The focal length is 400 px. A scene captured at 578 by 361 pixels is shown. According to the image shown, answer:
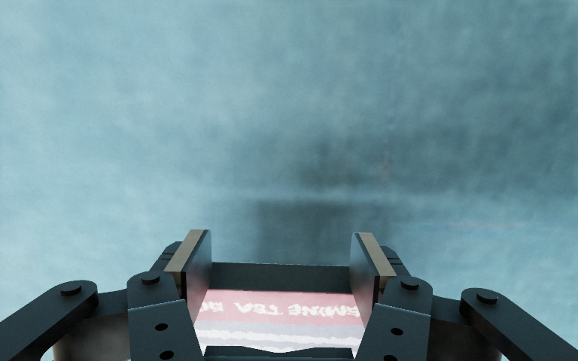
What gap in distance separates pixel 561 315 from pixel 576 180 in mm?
102

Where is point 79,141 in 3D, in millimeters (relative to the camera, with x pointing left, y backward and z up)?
(105, -201, 20)

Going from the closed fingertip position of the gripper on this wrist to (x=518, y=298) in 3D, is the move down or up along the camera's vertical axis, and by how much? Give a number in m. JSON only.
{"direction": "down", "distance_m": 0.045}

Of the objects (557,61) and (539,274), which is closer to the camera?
(557,61)

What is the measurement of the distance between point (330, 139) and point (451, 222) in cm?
8.6

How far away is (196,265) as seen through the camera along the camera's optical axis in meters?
0.13

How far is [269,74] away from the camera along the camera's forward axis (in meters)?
0.18

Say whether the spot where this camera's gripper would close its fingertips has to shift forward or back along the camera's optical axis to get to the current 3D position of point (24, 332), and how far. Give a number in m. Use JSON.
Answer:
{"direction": "back", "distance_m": 0.066}

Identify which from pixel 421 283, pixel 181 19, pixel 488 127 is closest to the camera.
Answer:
pixel 421 283

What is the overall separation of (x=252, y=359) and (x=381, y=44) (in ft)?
0.48

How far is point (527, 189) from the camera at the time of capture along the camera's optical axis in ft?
0.70

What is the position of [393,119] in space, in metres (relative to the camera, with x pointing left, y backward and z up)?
(-0.051, -0.195, 0.030)

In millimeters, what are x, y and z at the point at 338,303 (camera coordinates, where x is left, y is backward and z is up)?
(-19, -153, -47)

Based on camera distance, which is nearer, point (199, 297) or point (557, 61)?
point (199, 297)

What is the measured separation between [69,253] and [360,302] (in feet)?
0.60

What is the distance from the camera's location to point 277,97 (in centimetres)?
19.0

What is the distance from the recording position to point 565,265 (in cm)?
23.8

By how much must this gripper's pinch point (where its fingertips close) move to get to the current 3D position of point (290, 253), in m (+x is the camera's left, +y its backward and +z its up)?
(-0.004, -0.083, -0.013)

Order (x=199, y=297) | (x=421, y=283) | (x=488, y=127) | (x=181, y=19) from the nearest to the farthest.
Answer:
(x=421, y=283) < (x=199, y=297) < (x=181, y=19) < (x=488, y=127)

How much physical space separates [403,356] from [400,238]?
6.37 inches

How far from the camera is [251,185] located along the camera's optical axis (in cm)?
21.3

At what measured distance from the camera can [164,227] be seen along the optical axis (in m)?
0.23

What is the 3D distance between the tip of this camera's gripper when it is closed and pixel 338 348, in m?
0.07

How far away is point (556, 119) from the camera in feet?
0.64

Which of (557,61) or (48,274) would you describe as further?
(48,274)

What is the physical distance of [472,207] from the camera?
219 mm
